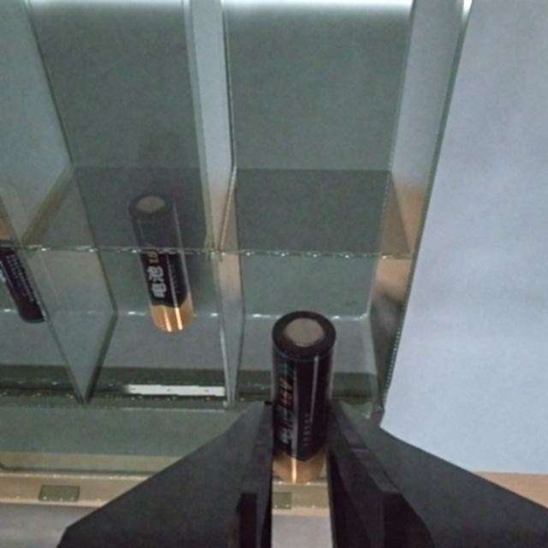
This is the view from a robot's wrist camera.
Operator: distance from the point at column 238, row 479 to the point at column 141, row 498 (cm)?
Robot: 1.5 cm.
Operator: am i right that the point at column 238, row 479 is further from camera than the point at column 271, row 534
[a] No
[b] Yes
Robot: a
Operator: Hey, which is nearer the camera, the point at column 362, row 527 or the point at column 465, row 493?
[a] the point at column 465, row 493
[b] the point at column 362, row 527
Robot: a
